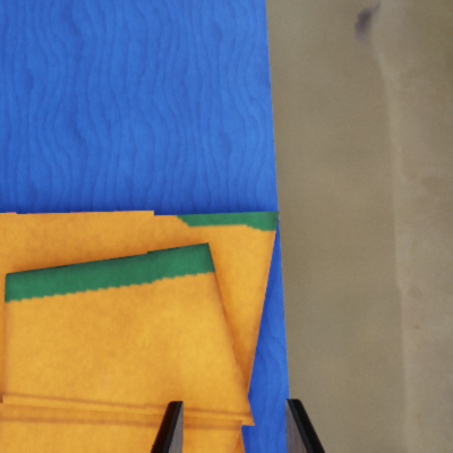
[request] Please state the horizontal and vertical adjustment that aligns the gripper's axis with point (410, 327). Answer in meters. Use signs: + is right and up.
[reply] (0.152, 0.006)
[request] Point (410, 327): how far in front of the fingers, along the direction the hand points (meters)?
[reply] 0.100
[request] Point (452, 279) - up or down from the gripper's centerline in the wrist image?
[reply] up
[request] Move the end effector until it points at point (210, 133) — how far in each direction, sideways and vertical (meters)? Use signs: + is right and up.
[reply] (-0.012, 0.137)
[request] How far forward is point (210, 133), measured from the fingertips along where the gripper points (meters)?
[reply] 0.016
